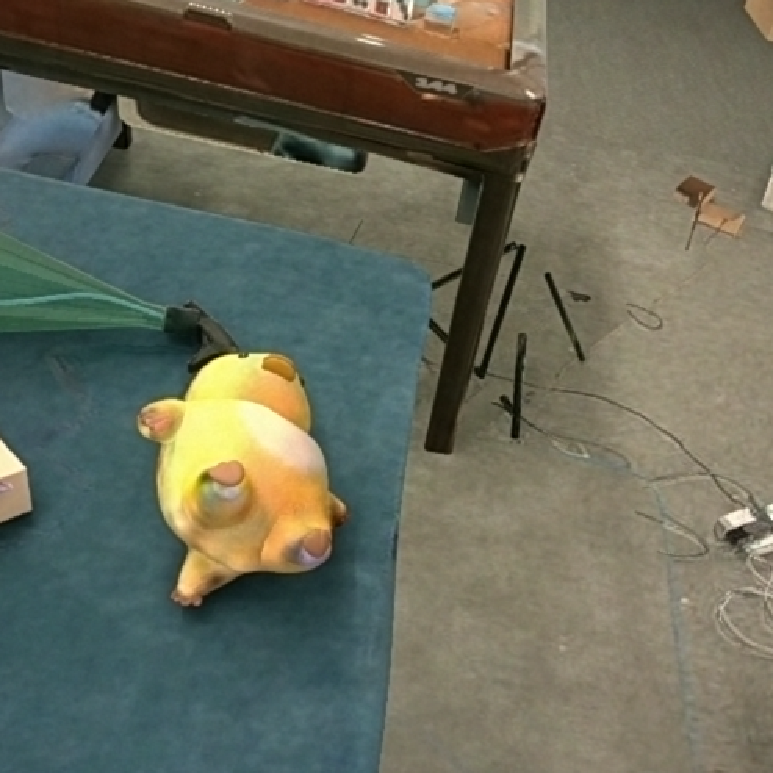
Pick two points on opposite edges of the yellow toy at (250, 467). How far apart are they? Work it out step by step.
True span ≈ 11.0 cm
Edge pixels: (159, 497), (319, 446)
Span in the image = √((319 - 159)² + (497 - 446)²) = 168 px
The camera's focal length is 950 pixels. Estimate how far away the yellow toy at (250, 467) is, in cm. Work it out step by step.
Depth = focal length · true span / span in the image = 950 · 11.0 / 168 = 62.2 cm
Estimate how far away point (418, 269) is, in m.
1.00
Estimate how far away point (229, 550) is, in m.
0.62
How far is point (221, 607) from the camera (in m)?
0.65
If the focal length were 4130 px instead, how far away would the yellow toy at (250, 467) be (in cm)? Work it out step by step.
Depth = focal length · true span / span in the image = 4130 · 11.0 / 168 = 270.4 cm
